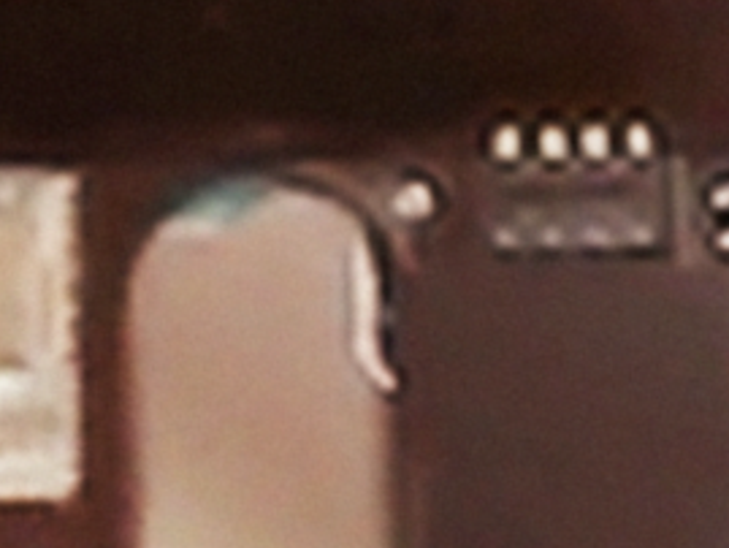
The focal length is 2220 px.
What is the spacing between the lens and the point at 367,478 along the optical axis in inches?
4.87

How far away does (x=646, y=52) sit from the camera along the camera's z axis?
0.131 metres

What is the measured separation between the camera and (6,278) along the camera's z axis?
124mm

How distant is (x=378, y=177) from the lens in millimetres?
128

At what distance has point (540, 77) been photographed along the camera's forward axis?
0.130 m

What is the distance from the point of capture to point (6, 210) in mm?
125

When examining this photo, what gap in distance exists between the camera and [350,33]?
0.425ft

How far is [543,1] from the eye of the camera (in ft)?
0.429

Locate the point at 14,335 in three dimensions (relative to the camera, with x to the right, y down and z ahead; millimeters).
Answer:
(-20, 3, 124)

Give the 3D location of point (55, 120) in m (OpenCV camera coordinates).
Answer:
(-0.018, -0.009, 0.127)

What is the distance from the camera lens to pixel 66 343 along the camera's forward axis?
0.406ft
